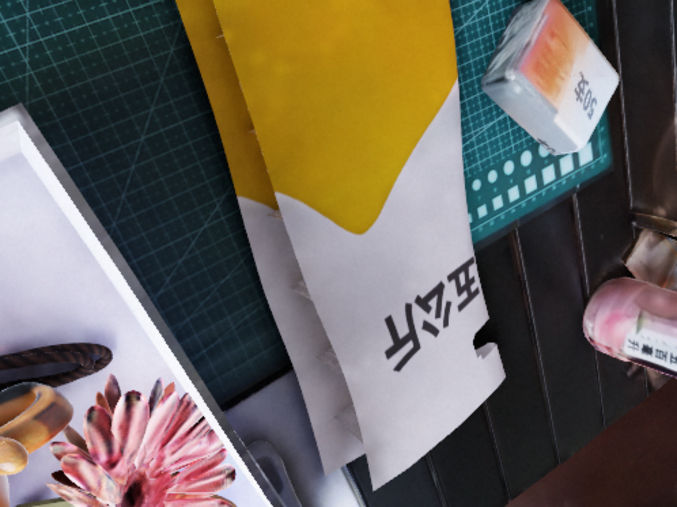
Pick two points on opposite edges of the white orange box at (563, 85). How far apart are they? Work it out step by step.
Physical span ≈ 8.0 cm
Edge pixels: (504, 30), (599, 118)
Apparent span = √((599 - 504)² + (118 - 30)²) = 129 px
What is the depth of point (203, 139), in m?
0.27
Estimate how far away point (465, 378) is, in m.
0.36
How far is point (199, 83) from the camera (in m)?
0.27
